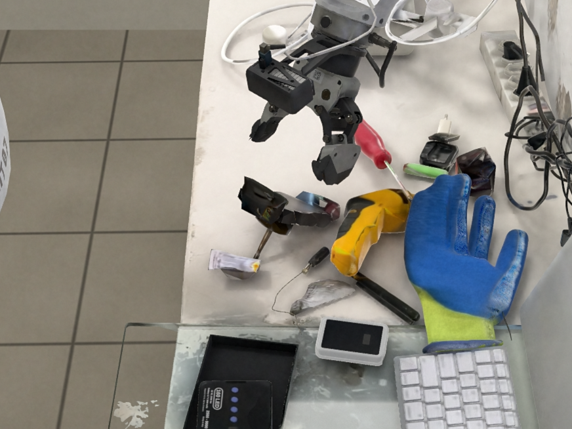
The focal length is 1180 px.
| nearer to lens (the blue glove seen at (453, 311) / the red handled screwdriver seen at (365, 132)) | the blue glove |
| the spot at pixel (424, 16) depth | 5.1 ft |
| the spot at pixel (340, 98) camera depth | 4.2 ft |
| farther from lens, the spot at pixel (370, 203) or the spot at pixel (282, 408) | the spot at pixel (370, 203) |
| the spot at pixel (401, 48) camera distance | 5.3 ft |
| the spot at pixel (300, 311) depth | 4.2 ft |
